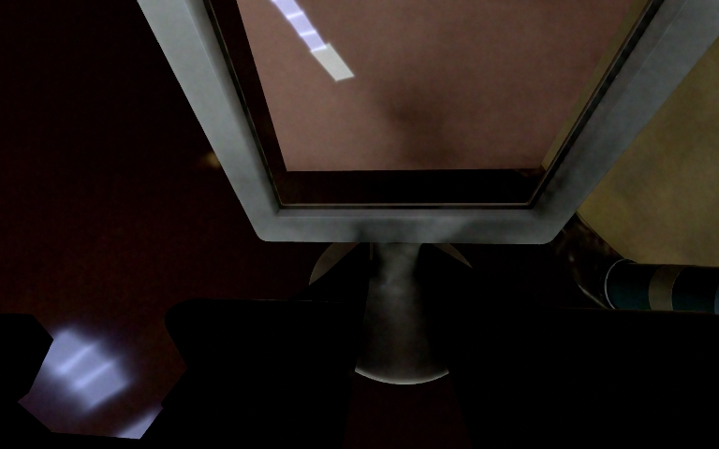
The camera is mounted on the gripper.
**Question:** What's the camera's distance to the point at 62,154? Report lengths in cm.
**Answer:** About 15 centimeters.

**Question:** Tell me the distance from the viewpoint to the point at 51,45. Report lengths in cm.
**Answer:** About 15 centimeters.

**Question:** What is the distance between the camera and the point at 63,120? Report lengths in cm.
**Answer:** About 15 centimeters.

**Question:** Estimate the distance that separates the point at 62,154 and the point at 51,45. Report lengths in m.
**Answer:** About 0.08 meters.

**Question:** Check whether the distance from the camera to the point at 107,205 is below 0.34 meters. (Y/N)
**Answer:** Y.

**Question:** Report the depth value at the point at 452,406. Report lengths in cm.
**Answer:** About 19 centimeters.

